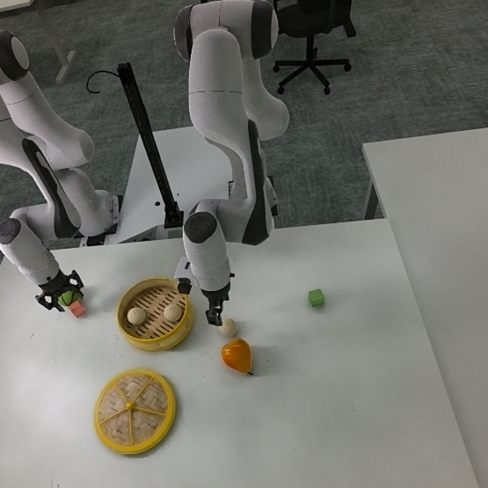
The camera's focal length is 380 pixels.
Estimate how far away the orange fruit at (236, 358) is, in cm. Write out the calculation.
Physical size ≈ 8.5 cm
Edges: (235, 339), (237, 371)
Size in pixels = √((237 - 235)² + (371 - 339)²) = 32 px
Depth = focal length × physical size / size in pixels = 380 × 8.5 / 32 = 100.9 cm
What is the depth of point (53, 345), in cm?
117.1
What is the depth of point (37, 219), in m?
0.968
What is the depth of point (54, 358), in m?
1.143
